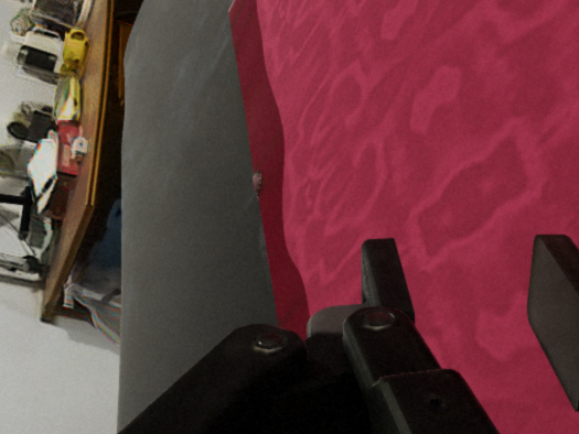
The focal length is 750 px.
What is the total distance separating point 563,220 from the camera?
24.4 centimetres

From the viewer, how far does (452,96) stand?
0.315 m

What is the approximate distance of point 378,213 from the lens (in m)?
0.352

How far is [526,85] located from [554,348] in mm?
148

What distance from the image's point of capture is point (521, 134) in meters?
0.272

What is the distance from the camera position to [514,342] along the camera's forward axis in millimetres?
252

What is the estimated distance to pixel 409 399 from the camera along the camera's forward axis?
0.096 m

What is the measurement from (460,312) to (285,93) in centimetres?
25.5

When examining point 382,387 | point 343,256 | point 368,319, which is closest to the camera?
point 382,387

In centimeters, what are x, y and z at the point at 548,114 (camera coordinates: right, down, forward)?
(9.0, -3.6, 26.1)

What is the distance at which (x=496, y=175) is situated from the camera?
0.279 meters

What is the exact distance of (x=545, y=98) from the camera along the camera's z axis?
265 mm

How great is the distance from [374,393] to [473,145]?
0.207 meters

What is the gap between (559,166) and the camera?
0.251m

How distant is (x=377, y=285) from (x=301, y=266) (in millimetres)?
278

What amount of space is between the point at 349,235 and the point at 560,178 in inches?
5.57

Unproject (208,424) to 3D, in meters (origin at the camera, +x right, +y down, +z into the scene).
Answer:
(-0.011, 0.028, 0.100)

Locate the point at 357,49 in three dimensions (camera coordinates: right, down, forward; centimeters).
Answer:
(3.7, -9.1, 40.8)

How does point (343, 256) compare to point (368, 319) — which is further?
point (343, 256)

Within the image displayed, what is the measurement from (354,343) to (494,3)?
225 millimetres

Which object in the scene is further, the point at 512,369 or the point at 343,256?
the point at 343,256

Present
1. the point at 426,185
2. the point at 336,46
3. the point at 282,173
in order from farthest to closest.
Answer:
the point at 282,173, the point at 336,46, the point at 426,185

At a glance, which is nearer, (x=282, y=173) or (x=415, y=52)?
(x=415, y=52)
